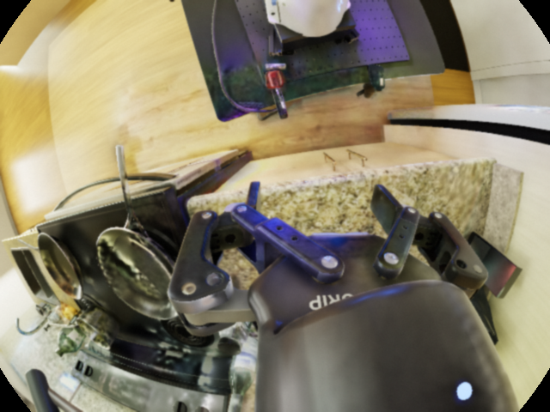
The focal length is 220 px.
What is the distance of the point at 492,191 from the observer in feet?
1.263

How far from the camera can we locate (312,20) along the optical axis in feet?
0.990

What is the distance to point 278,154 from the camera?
131.1 centimetres

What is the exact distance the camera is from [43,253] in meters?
0.483

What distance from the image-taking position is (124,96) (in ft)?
3.995

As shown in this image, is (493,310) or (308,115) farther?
(308,115)

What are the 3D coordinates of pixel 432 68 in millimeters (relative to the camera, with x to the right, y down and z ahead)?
(450, -394, 426)

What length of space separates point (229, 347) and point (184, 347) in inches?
13.39

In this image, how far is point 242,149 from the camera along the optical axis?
4.320ft

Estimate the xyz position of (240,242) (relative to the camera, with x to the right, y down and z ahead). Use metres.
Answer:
(-0.019, 0.020, 0.118)

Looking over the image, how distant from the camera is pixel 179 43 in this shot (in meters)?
1.080

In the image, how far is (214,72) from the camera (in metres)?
0.490

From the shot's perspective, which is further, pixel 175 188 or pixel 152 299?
pixel 152 299

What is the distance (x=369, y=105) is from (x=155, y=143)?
1.422 meters

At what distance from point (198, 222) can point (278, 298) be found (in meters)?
0.056

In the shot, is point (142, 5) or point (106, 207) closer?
point (106, 207)

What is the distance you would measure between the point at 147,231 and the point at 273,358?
0.493 m
